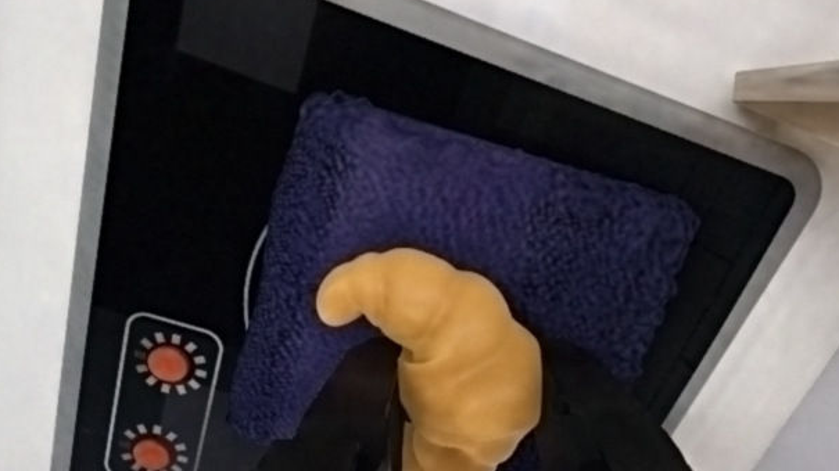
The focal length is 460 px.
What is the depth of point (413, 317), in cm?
9.2
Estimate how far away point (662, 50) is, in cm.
12.0
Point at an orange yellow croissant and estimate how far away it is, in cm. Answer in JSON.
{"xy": [411, 291], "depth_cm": 9.2}
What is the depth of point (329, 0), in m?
0.112
